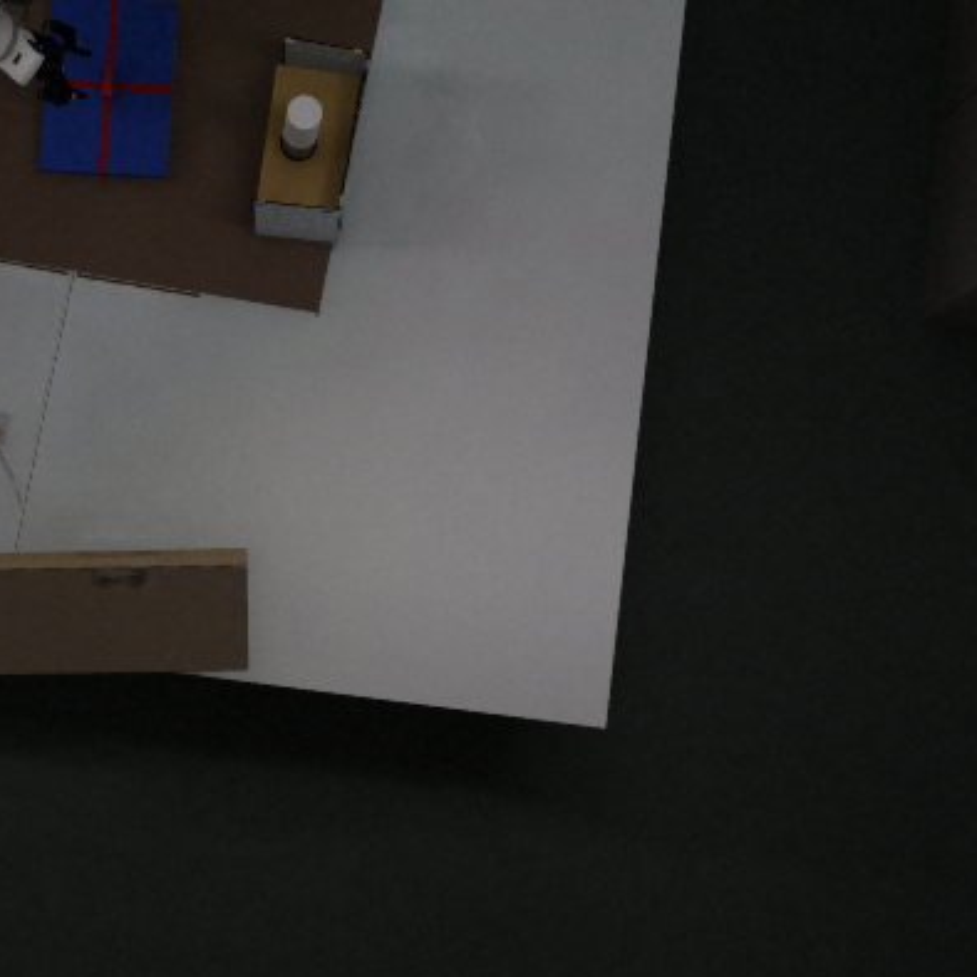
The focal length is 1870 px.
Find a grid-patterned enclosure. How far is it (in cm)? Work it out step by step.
Pixel: (318, 192)
Opposite edges: (292, 237), (328, 45)
Size in pixels = sqrt((328 - 292)^2 + (237 - 45)^2) = 195 px
Real size ≈ 34.9 cm
Depth = focal length * real size / size in pixels = 1870 * 34.9 / 195 = 334.7 cm
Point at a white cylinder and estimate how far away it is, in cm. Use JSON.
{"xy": [303, 110], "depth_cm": 314.4}
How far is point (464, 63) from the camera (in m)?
3.476
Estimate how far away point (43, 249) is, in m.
3.459
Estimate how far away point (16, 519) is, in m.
3.411
